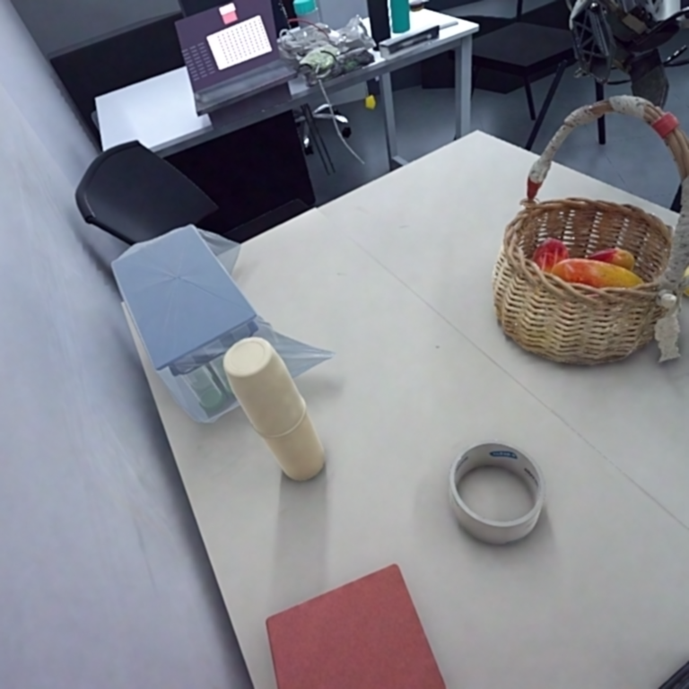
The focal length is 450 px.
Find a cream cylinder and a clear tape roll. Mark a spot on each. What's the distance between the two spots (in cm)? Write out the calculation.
Cream cylinder: pixel (306, 457), depth ≈ 48.1 cm
Clear tape roll: pixel (485, 455), depth ≈ 46.9 cm
Offset across the image ≈ 18.7 cm
Depth offset = 48.1 − 46.9 = 1.2 cm
Straight-line distance = √(offset across the image² + depth offset²) = √(18.7² + 1.2²) = 18.7 cm
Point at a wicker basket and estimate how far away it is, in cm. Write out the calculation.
Pixel: (661, 283)
Opposite edges: (590, 105), (590, 364)
Size in the image = 364 − 105 = 259 px
True size ≈ 27.3 cm
Depth = focal length × true size / size in the image = 450 × 27.3 / 259 = 47.4 cm
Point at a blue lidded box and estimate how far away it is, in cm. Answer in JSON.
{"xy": [171, 313], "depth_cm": 53.5}
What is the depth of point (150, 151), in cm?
120.7
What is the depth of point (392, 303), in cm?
67.3
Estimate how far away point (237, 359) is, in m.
0.386
